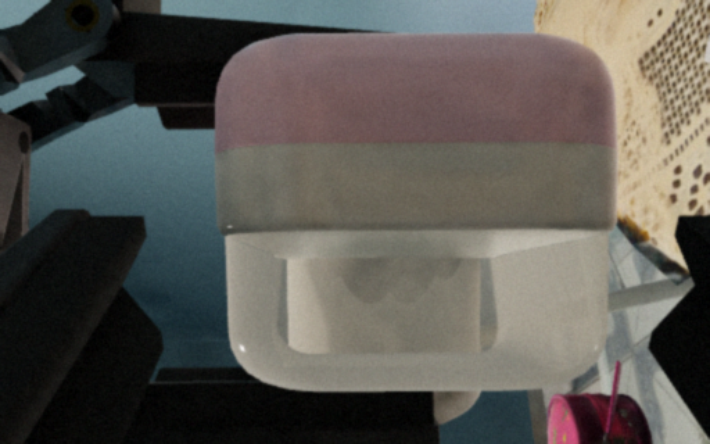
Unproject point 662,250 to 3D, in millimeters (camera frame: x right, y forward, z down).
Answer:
(190, 405, 18)

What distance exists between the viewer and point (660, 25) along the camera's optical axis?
15.95 inches

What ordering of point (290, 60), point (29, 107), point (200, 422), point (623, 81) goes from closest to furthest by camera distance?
point (290, 60), point (200, 422), point (29, 107), point (623, 81)

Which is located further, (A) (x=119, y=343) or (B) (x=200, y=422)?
(B) (x=200, y=422)

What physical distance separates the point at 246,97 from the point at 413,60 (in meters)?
0.02

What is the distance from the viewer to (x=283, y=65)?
3.18 inches

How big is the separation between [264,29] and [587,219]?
0.07m

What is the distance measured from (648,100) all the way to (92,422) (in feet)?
1.40

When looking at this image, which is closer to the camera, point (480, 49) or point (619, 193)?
point (480, 49)

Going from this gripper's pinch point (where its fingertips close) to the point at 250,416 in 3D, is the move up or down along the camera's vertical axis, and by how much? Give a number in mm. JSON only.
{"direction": "down", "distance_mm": 30}

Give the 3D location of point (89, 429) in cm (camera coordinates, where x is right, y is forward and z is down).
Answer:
(-3.0, 7.3, 2.3)

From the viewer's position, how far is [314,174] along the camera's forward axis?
79 millimetres

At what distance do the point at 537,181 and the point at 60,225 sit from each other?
2.34 inches

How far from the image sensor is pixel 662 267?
1.330 ft

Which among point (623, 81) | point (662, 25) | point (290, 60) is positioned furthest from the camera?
point (623, 81)

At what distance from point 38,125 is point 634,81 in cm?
40.0

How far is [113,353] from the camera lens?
3.28 inches

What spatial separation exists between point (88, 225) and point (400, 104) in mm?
43

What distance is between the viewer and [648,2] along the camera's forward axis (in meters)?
0.42

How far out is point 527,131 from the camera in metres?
0.08

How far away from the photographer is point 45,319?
65mm

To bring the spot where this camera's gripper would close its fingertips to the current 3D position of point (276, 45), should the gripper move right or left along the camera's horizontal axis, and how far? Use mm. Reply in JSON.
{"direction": "left", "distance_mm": 17}

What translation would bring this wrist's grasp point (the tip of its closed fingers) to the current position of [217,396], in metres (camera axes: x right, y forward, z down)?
(-0.032, 0.013, 0.026)

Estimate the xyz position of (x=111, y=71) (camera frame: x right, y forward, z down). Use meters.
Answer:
(-0.046, 0.125, -0.029)

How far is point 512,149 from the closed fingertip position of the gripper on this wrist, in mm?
28

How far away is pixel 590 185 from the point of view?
3.17 inches

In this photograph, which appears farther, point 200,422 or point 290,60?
point 200,422
